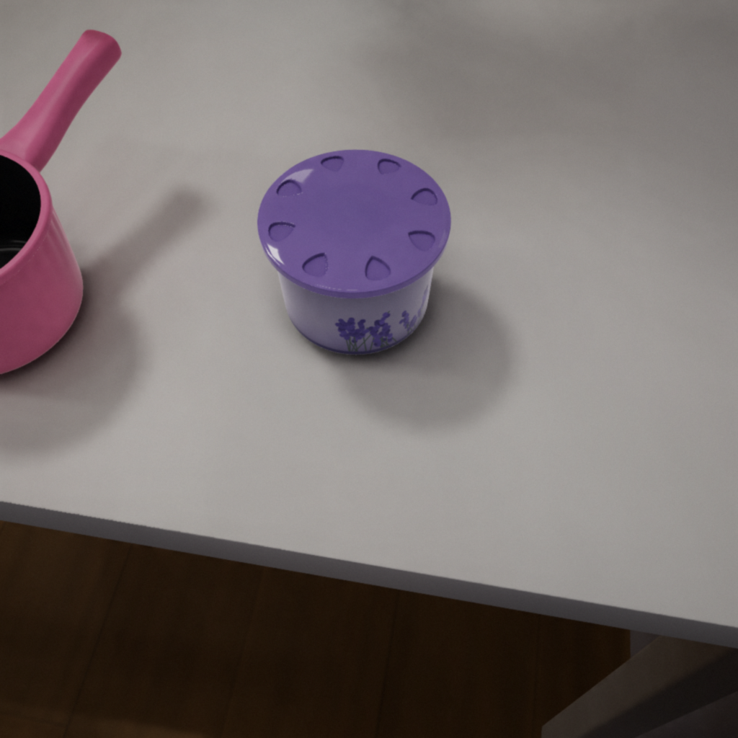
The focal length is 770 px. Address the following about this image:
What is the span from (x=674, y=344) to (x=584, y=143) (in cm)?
12.9

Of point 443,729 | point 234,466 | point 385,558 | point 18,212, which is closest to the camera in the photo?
point 385,558

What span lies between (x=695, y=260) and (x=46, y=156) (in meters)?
0.294

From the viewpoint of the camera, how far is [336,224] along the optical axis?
0.976 feet

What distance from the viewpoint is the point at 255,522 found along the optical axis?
292 mm

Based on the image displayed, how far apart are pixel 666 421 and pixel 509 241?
0.367 feet

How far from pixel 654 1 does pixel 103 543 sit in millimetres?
931

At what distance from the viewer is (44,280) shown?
30.7cm

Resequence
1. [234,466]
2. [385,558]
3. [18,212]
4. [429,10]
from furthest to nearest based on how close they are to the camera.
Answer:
[429,10] → [18,212] → [234,466] → [385,558]

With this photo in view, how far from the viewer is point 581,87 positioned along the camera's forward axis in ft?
1.400

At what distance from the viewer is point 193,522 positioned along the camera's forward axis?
0.958 feet

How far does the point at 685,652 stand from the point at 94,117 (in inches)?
18.95

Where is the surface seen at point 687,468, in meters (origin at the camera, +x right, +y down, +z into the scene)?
(0.126, 0.039, 0.303)

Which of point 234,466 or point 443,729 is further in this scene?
point 443,729

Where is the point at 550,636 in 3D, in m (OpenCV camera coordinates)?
(0.236, 0.346, 0.996)

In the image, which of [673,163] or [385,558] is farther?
[673,163]

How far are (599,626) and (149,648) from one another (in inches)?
22.96

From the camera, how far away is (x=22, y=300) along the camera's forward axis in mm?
300

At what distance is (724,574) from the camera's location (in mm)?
280

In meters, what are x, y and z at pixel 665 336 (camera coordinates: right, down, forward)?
(0.130, -0.014, 0.337)

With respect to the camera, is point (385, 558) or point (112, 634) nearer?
point (385, 558)

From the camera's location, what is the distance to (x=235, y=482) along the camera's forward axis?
301 millimetres

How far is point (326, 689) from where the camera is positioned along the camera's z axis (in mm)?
963
